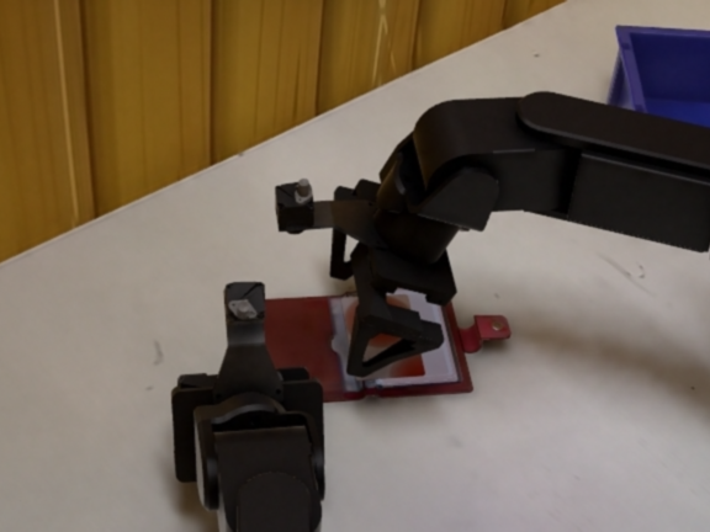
Compute the depth of the point at (x=624, y=388) in camera coordinates.
115 cm

Judge whether the point at (x=607, y=142) lies more than 200 cm away from the camera. Write 1 for yes and 0 for no.
0

From the camera, how far is the point at (x=462, y=53)?
144 cm

The point at (x=15, y=355) — depth?
114 cm

